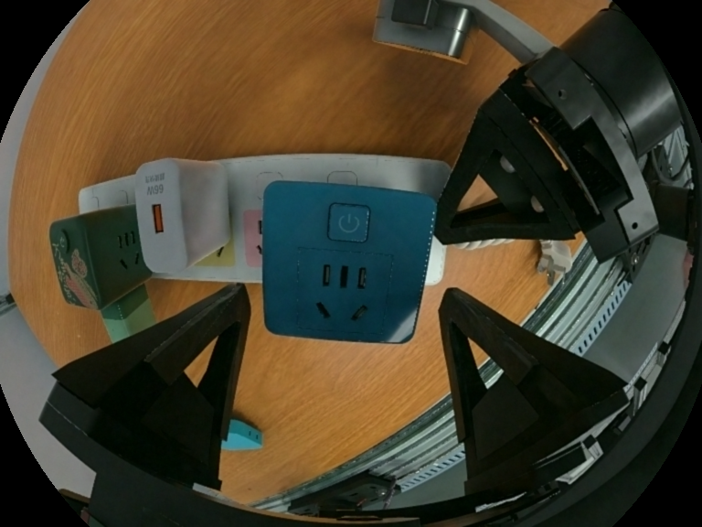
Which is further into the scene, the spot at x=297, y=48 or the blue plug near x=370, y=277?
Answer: The spot at x=297, y=48
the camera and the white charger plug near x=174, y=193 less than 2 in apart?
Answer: No
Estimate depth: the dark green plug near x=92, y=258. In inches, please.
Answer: Roughly 3 in
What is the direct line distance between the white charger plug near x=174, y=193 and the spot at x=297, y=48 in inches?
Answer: Roughly 5 in
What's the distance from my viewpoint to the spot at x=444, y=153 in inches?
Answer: Roughly 6 in
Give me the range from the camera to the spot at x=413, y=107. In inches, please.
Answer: Roughly 6 in
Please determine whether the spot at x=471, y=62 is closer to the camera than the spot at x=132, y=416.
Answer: No
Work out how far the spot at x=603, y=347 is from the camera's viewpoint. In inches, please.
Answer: Roughly 9 in
